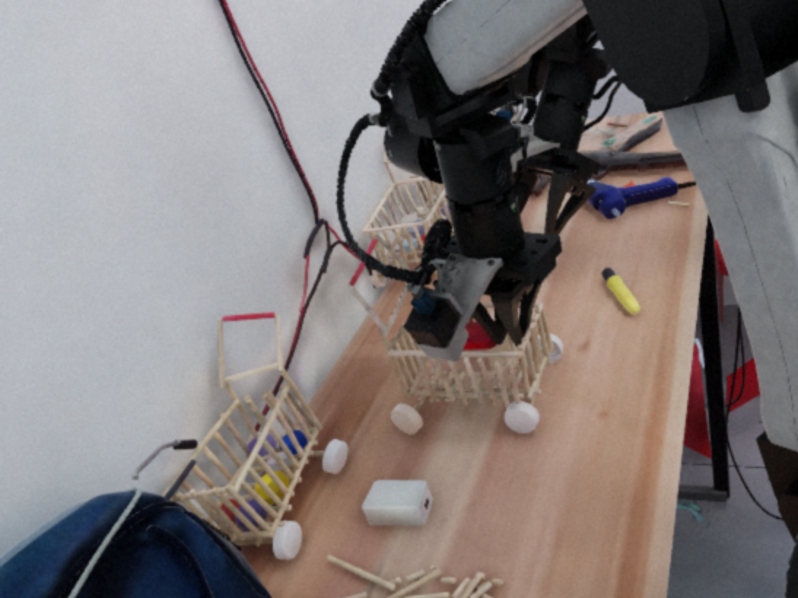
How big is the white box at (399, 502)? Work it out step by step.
Actual size ≈ 5.7 cm
Edges: (363, 502), (431, 502)
Apparent size = 431 - 363 = 68 px
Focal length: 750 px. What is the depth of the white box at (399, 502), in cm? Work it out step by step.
Depth = focal length · actual size / apparent size = 750 · 5.7 / 68 = 62.9 cm
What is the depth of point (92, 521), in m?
0.480
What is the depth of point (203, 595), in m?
0.506
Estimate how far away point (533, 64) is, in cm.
83.0
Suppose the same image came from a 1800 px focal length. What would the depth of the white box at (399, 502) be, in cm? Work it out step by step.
Depth = focal length · actual size / apparent size = 1800 · 5.7 / 68 = 150.9 cm
